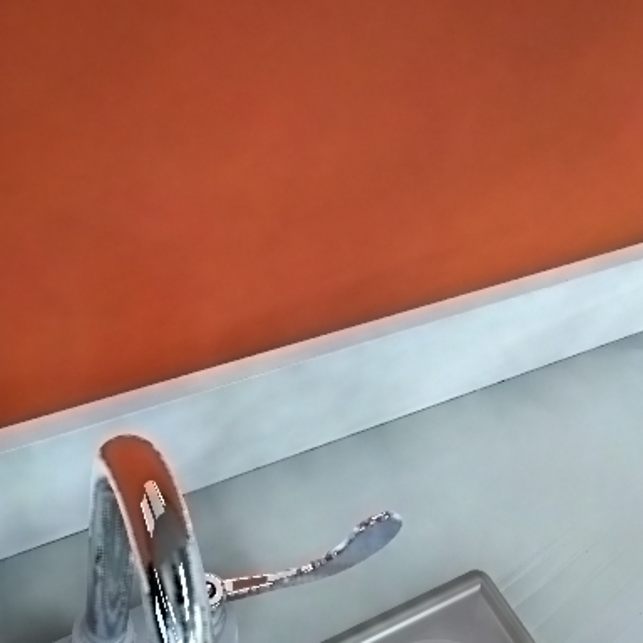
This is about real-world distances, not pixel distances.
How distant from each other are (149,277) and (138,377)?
75 millimetres

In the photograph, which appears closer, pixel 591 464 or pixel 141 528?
pixel 141 528

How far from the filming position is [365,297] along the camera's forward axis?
1.738 ft

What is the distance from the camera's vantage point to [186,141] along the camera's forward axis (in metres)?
0.371

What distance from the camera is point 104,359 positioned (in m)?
0.446

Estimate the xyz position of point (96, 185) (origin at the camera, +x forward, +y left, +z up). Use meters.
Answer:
(0.363, 0.093, 0.056)

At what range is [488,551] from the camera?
1.900 ft

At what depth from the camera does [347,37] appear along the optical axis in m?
0.376

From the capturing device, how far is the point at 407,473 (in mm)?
609

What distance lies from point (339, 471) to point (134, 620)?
17.8cm

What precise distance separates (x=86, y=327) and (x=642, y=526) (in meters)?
0.416

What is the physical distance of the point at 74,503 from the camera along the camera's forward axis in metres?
0.501

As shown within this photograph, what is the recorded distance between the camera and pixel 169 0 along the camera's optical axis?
320 millimetres

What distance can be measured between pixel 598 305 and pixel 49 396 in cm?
42.3

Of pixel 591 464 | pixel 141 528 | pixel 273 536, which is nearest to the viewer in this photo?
pixel 141 528

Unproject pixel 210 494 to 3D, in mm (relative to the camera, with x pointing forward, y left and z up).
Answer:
(564, 72, -111)
